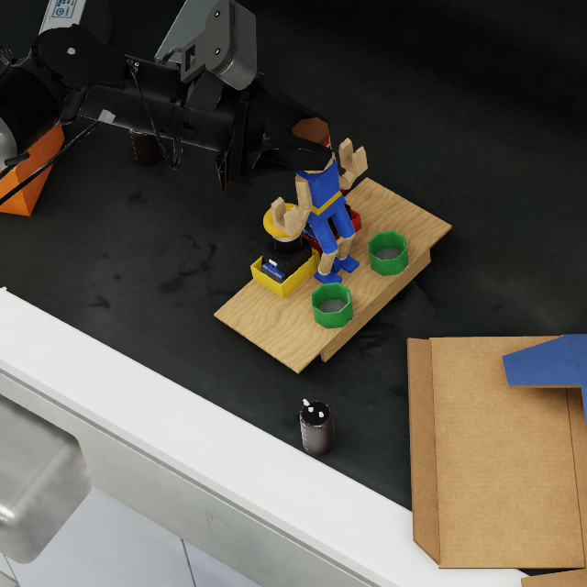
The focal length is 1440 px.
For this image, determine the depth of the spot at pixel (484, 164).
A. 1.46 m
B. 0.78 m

A

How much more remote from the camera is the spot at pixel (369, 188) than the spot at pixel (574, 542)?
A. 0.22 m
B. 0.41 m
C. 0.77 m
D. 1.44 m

A

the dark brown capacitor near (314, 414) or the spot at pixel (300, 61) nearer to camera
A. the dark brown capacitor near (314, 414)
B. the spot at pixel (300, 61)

A

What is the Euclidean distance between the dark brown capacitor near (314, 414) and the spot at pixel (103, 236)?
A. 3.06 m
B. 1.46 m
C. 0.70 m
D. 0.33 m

D

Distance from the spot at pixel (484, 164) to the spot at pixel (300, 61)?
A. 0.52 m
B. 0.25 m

B

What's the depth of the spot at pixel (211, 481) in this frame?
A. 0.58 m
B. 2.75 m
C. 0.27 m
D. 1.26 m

D

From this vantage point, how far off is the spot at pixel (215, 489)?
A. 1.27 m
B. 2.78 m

A

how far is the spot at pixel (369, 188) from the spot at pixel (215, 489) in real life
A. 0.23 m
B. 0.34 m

B

